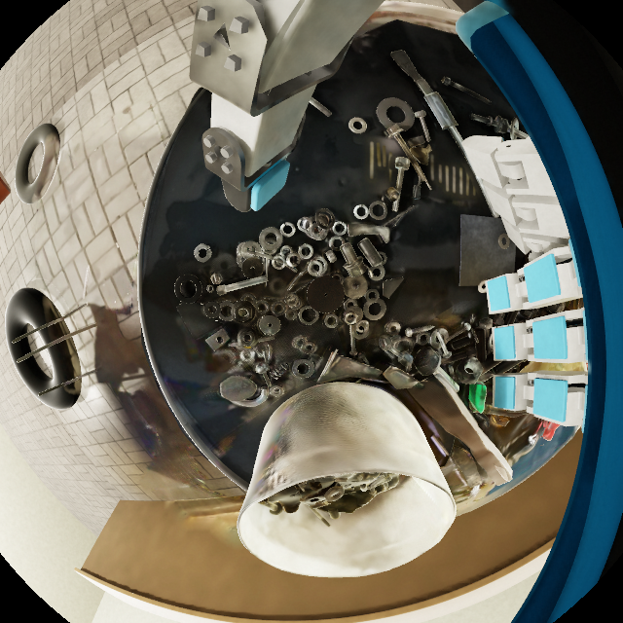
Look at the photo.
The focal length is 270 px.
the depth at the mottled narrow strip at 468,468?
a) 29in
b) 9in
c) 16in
b

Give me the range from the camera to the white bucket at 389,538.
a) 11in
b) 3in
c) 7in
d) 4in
c

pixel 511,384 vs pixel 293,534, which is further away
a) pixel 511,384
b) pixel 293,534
b

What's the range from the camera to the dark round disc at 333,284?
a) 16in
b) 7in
b

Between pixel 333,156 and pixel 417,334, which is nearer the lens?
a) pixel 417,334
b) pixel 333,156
b

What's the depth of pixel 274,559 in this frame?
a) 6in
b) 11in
a

